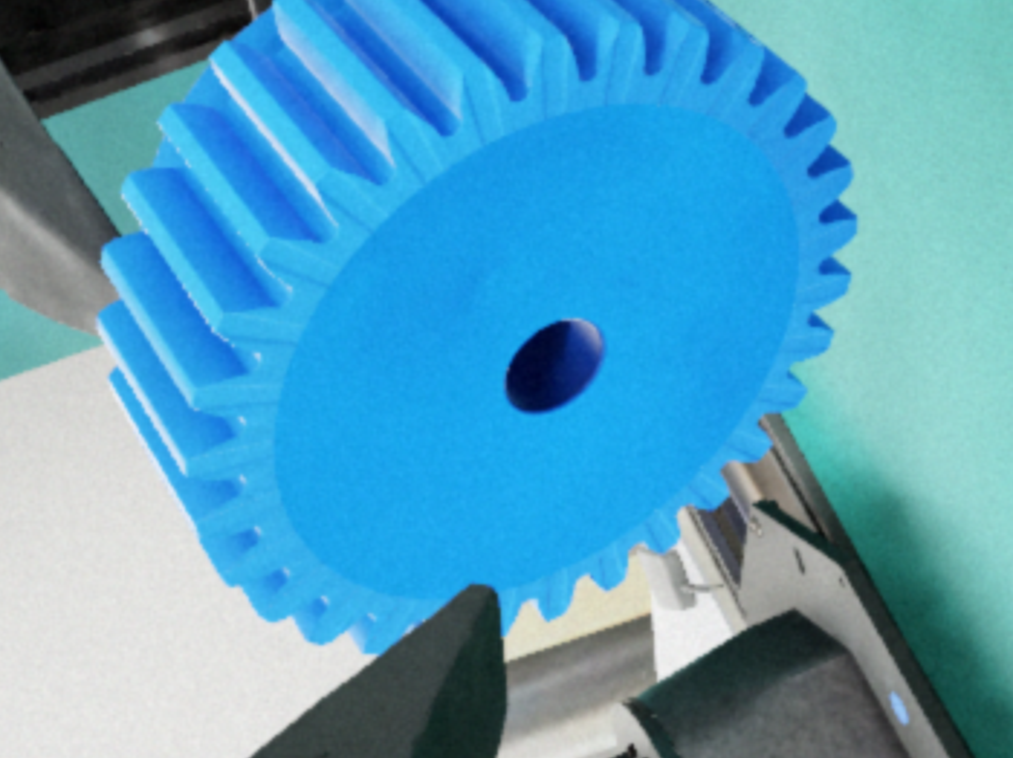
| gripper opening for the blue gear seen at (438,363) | 8.9 centimeters. |
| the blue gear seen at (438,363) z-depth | 22.3 centimeters. |
